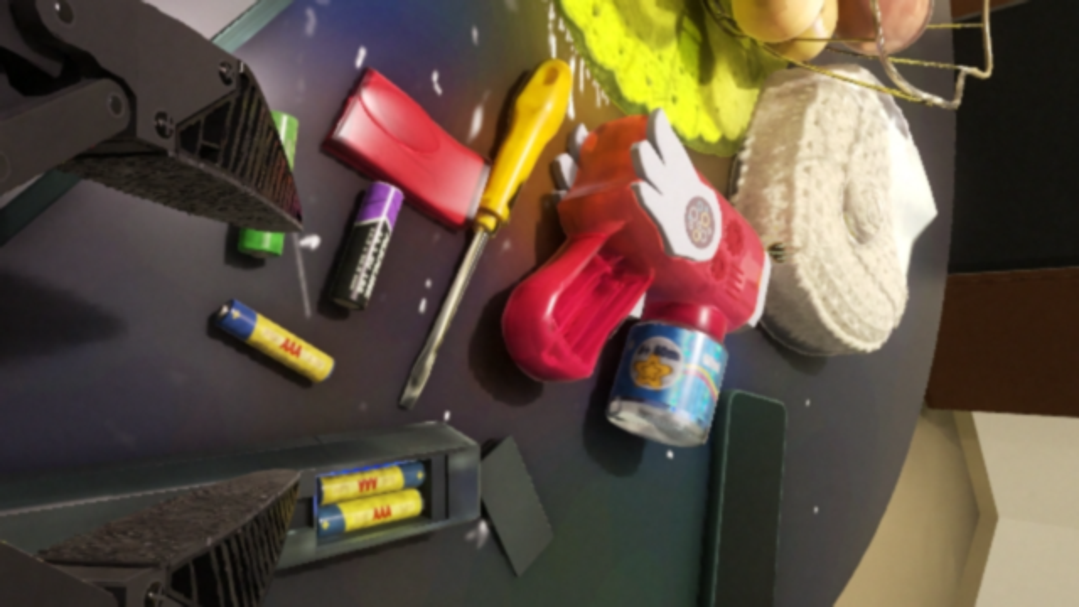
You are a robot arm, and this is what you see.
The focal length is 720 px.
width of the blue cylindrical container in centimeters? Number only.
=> 5.2
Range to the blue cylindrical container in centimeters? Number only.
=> 34.7
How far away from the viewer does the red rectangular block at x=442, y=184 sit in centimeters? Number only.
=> 30.5
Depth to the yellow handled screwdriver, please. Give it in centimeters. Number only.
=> 32.8
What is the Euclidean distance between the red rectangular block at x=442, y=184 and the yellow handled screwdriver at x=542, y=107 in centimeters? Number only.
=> 6.3
